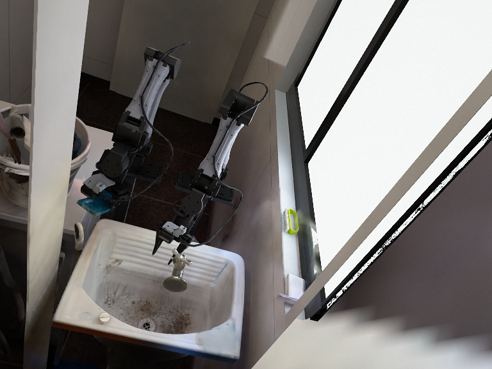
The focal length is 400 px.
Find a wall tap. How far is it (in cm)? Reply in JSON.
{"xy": [170, 282], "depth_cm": 91.1}
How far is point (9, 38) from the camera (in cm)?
223.5
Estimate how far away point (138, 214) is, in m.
2.57
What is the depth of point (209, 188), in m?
1.16
